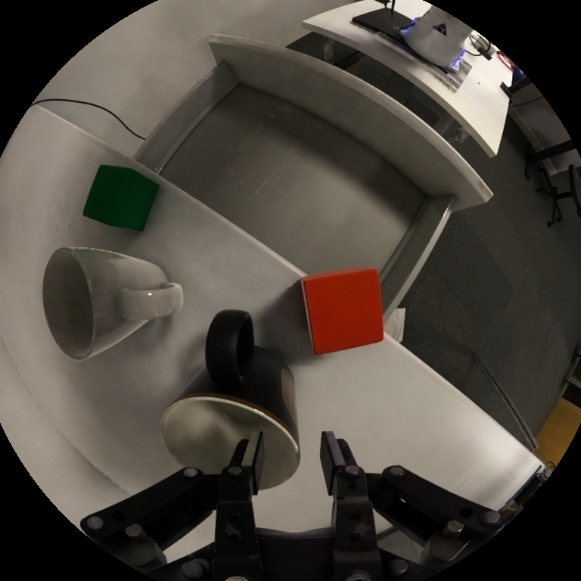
Query: Looking down the gripper's axis, how far ahead of the tips is the red cube at (354, 311)? Report lengths in millimetres.
Result: 15
Query: On the wrist camera, does the arm need to shift up or down to be pointed dead at the red cube at (354, 311)?
Result: up
Query: Q: lateral offset of the red cube at (354, 311) from the end effector's fingertips. Report lengths in millimetres.
Result: 39 to the right
Query: The gripper must shift which way to line up with the spot at pixel (196, 284), left or right?
Result: left
Query: Measure the sideways offset of the spot at pixel (368, 242) from the jaws. Report lengths in millimetres.
Result: 138 to the right
Query: Does the hand's line of travel pass the spot at pixel (283, 333) at a distance of 30 mm or less?
Result: No
Query: how far ahead of the gripper tips is the spot at pixel (196, 284) along its axis
Report lengths in millimetres.
Result: 60
